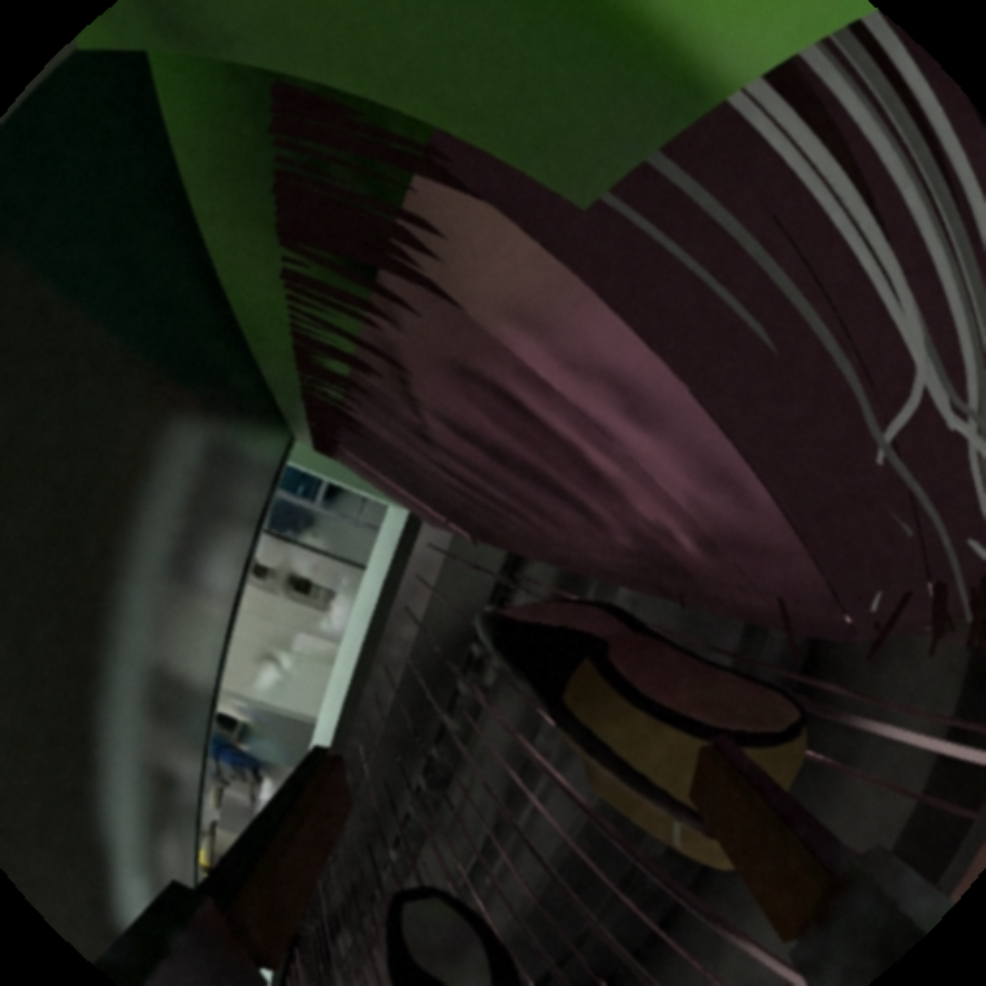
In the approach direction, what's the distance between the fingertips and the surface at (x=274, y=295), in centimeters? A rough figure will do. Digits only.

6

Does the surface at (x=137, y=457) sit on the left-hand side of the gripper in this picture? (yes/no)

yes

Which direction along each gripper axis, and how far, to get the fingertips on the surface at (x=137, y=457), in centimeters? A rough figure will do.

left: 15, up: 8, forward: 6

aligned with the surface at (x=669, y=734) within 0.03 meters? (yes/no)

no

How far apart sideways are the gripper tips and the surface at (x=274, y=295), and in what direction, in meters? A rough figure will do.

left: 0.08

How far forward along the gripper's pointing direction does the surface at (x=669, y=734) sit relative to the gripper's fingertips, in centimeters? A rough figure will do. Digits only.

7

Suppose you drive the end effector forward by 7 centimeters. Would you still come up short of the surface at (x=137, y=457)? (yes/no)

no

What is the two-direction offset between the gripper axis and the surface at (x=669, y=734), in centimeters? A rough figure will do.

right: 6, down: 3

